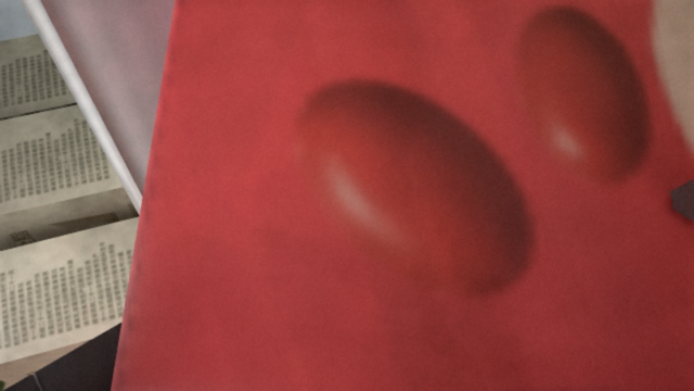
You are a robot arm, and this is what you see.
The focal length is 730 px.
- What's the depth to the surface at <80, 253>?
- 0.442 m
- Let me know the depth of the surface at <335, 174>.
- 0.071 m
- Along the viewing direction, how far away is the surface at <449, 52>?
- 0.078 m
- Length of the straight line joining the surface at <274, 217> and the surface at <80, 253>?
- 0.406 m
- How far away from the viewer does the surface at <318, 175> sit?
- 0.070 m
- Distance from the surface at <335, 174> to the surface at <449, 52>?
- 0.019 m
- How far is the surface at <214, 39> from where the picture was taken?
- 0.076 m
